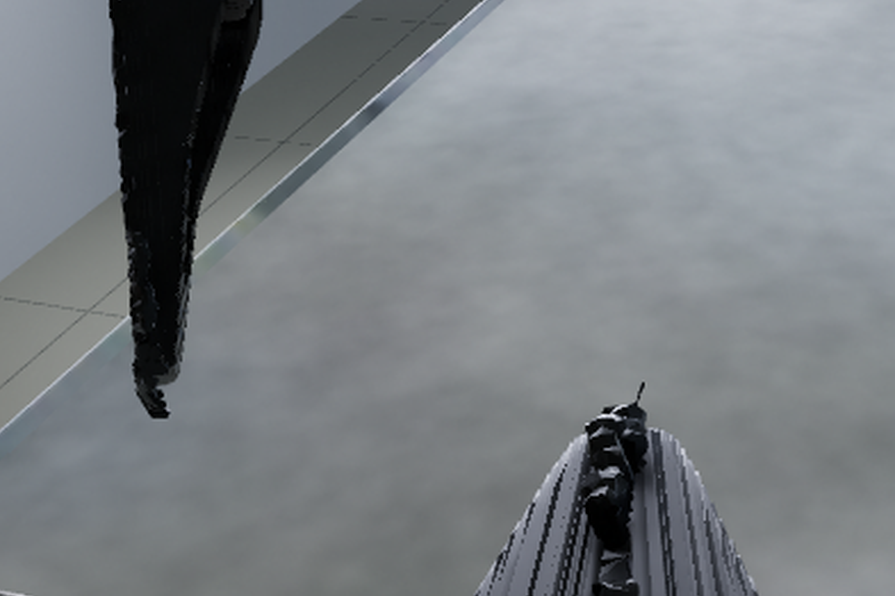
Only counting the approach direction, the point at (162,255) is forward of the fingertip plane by 9.3cm.
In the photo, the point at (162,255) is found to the left of the gripper.
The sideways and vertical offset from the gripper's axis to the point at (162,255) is 6.4cm left and 4.6cm down.
